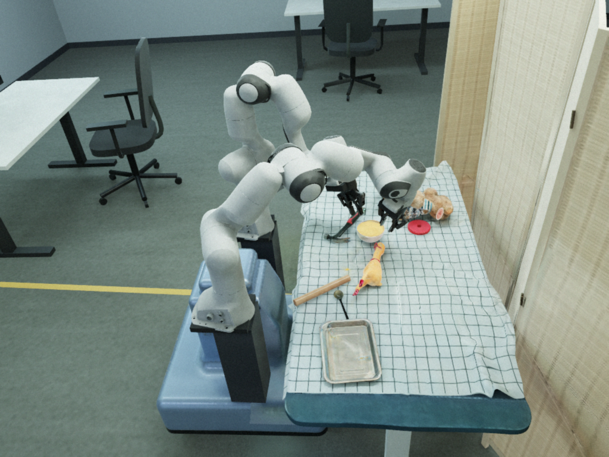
Q1. Find the distance between the red round disc at (414, 228) and the orange rubber chicken at (375, 271). Answer in m. Leave out the unit.
A1. 0.37

Q2. Let me know the depth of the red round disc at (414, 228). Answer in m. Leave out the unit.
A2. 2.07

Q3. Along the viewing direction, how far away is the orange rubber chicken at (375, 271)? Answer in m. Leave out the unit.
A3. 1.81

Q4. closest to cam between the point at (605, 169) and the silver metal tray at (352, 357)?
A4. point at (605, 169)

